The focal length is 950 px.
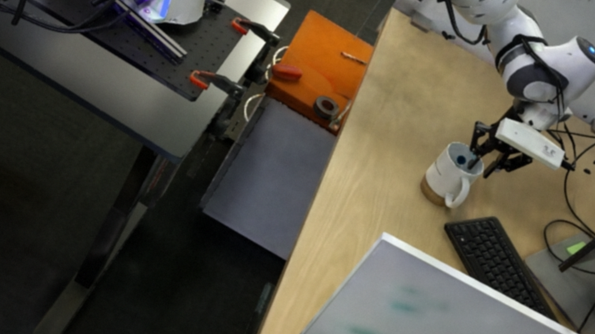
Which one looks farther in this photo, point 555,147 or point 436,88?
point 436,88

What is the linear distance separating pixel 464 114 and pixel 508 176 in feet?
0.621

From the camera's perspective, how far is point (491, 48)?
1764 mm

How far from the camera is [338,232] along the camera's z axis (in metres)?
1.794

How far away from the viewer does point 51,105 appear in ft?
9.052

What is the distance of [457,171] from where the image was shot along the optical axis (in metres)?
1.902

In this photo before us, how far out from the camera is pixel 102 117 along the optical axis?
161.9 centimetres

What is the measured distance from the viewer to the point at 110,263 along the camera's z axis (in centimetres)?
242.5

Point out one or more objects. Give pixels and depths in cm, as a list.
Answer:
- reddish rounded capsule [281, 68]: 238.6 cm

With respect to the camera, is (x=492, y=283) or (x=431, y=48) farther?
(x=431, y=48)

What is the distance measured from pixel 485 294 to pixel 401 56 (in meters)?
1.292

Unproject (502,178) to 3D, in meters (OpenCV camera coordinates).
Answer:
(0.462, 0.025, 2.148)

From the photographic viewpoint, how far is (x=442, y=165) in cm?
192.5

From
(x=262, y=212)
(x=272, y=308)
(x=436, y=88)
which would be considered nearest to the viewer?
(x=272, y=308)

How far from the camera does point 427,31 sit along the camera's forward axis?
2.404 metres

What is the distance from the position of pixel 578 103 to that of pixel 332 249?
1.037 meters

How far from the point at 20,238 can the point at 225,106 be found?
0.911 m

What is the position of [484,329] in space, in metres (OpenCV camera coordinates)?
(0.216, 0.188, 1.098)
